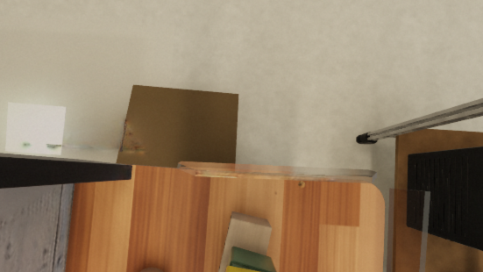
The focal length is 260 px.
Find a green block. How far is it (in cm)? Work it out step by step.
Pixel: (248, 257)
Edges: (228, 256), (274, 264)
Size in pixels = √((274 − 228)² + (264 − 256)²) = 47 px
Real size ≈ 2.9 cm
Depth = focal length × real size / size in pixels = 260 × 2.9 / 47 = 16.0 cm
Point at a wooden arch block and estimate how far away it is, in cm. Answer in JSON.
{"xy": [250, 229], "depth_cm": 17.3}
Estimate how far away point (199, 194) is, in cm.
20.4
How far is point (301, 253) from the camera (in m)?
0.201
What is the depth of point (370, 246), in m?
0.201
